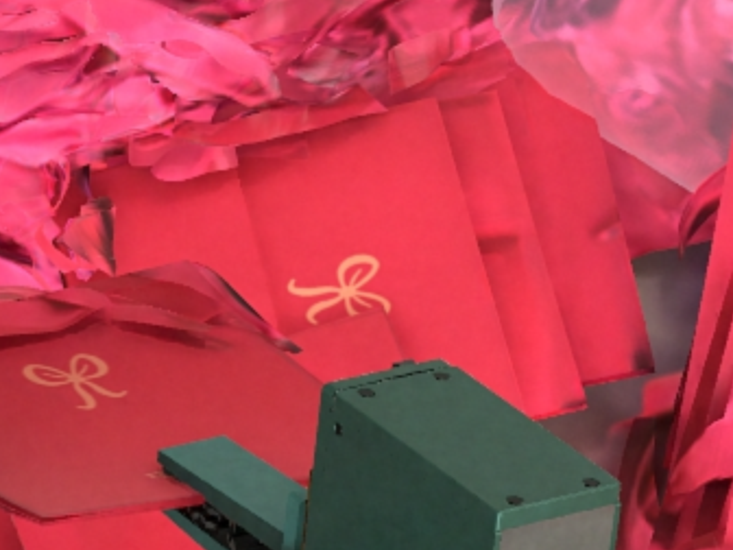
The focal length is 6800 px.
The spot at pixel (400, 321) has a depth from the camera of 2.32 m.
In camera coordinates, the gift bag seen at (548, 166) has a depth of 2.36 m.
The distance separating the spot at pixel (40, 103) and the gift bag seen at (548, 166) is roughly 0.18 m.
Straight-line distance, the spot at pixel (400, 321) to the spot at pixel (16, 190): 0.14 m.
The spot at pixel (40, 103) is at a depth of 2.34 m.
